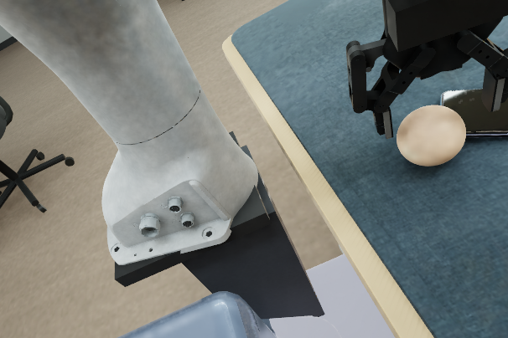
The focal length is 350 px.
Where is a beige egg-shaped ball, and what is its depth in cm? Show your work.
Position in the image: (439, 126)
Edge pixels: (431, 105), (431, 165)
Apparent size = 165 - 105 = 60 px
True size ~ 6.0 cm
Distance = focal length * true size / apparent size = 350 * 6.0 / 60 = 35.0 cm
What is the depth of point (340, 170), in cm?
42.4
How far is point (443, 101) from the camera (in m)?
0.413
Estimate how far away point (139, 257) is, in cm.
43.1
